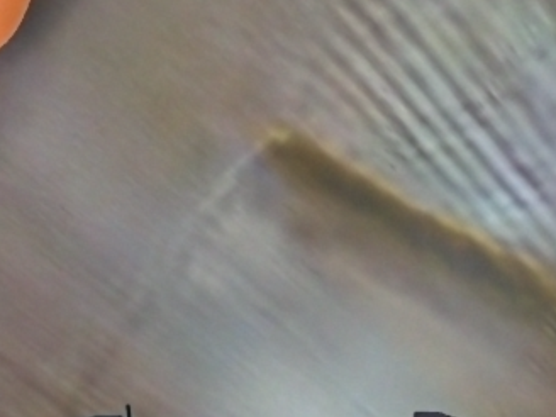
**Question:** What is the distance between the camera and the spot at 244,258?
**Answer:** About 190 millimeters.

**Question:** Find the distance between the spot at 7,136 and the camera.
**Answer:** Depth: 170 millimeters.

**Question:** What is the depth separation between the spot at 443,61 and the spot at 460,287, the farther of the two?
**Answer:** I'd say 27 millimeters.

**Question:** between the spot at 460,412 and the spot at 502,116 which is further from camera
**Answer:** The farther one is the spot at 460,412.

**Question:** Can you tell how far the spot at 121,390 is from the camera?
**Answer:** It's roughly 206 millimeters from the lens.

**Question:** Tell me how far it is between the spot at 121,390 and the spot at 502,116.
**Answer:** Around 120 millimeters.

